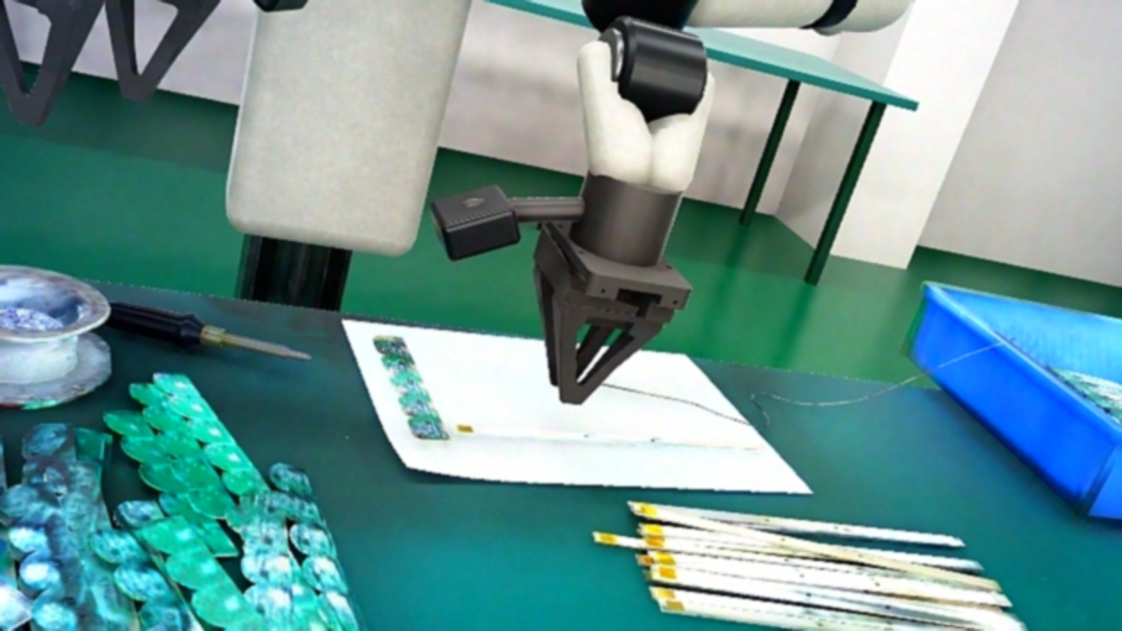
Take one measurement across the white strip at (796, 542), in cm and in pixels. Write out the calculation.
True size ~ 23.6 cm
Edges: (634, 508), (999, 586)
Size in the image = sqrt((999 - 634)**2 + (586 - 508)**2) = 373 px
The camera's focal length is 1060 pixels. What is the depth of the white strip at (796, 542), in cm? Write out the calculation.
Depth = focal length * true size / size in the image = 1060 * 23.6 / 373 = 67.1 cm
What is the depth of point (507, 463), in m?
0.64
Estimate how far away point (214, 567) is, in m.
0.47
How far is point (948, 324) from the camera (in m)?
0.99
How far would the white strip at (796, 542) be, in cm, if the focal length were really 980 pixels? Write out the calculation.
Depth = focal length * true size / size in the image = 980 * 23.6 / 373 = 62.0 cm
